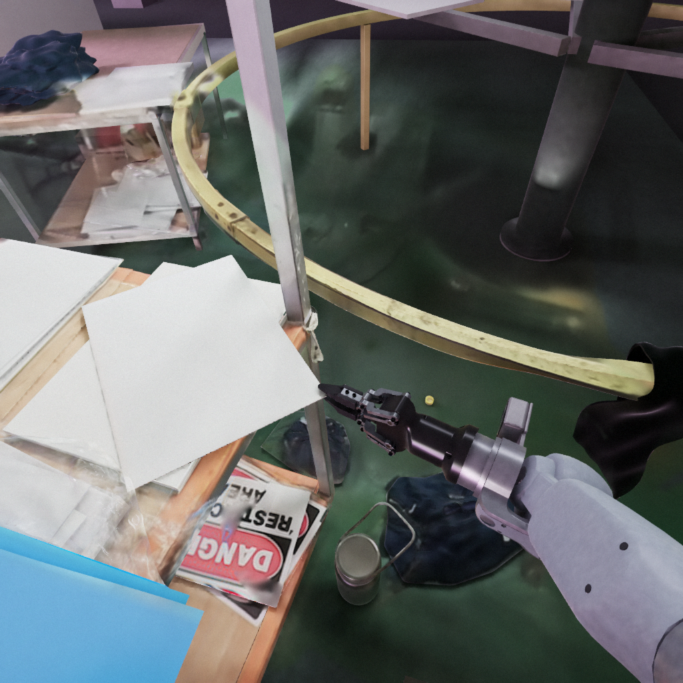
point-to-point distance the blue sheet at (47,555)–the white board at (163,352) (cm) = 29
farthest of the blue sheet at (47,555) and the white board at (163,352) = white board
deeper of the spot at (435,440) and the danger sign at (307,534) = danger sign at (307,534)
the spot at (439,540) camera depth (cm) = 113
